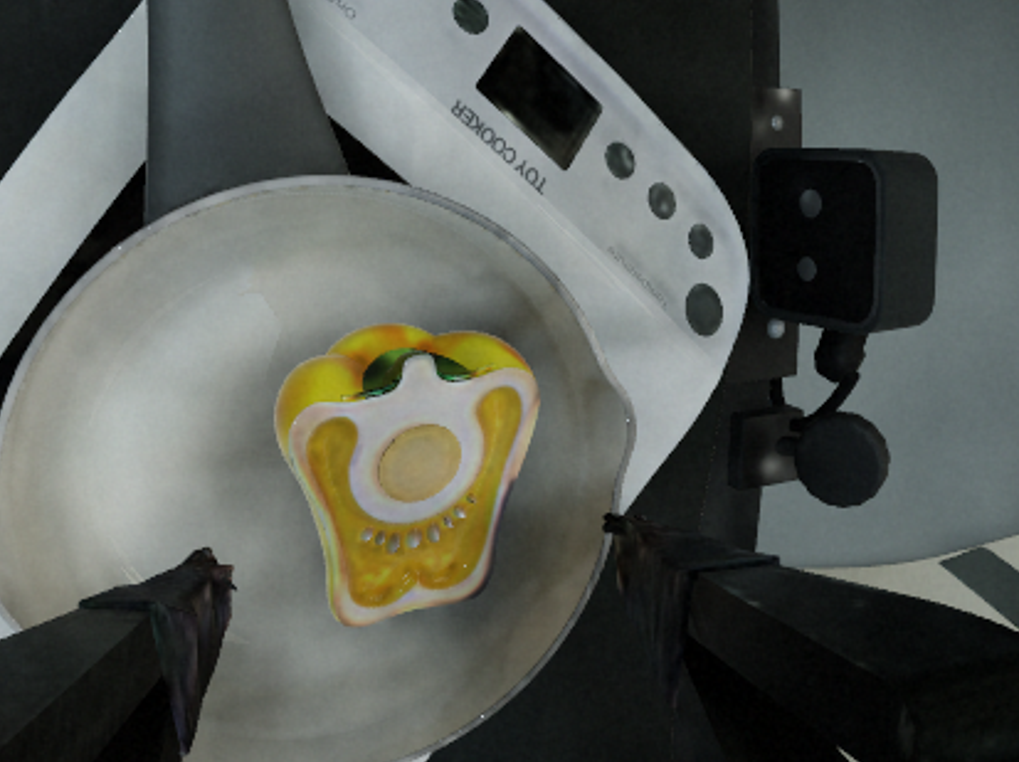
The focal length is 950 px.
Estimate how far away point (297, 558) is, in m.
0.193
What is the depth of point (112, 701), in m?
0.098
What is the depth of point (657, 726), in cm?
28.1
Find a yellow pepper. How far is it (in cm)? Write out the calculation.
Location: (386, 417)
Edges: (306, 498), (535, 426)
Apparent span = √((535 - 306)² + (498 - 426)²) = 240 px
Physical span ≈ 4.5 cm
Depth = focal length × physical span / apparent span = 950 × 4.5 / 240 = 17.8 cm
